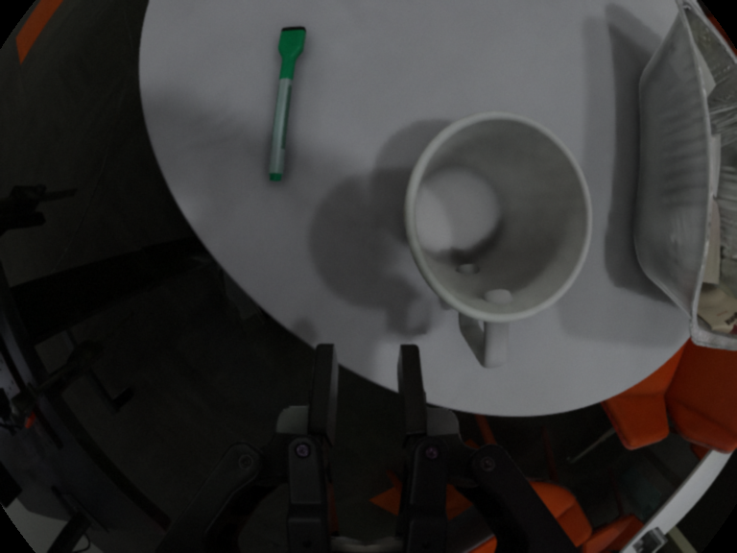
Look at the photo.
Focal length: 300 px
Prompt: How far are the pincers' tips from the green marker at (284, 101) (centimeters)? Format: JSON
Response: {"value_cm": 17.2}

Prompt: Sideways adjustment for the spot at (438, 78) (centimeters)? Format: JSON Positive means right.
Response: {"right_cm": 5.1}

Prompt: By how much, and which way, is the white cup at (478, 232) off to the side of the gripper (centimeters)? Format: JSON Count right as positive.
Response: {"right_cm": 7.8}

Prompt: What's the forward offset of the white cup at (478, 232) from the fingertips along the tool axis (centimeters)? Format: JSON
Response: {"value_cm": 10.0}

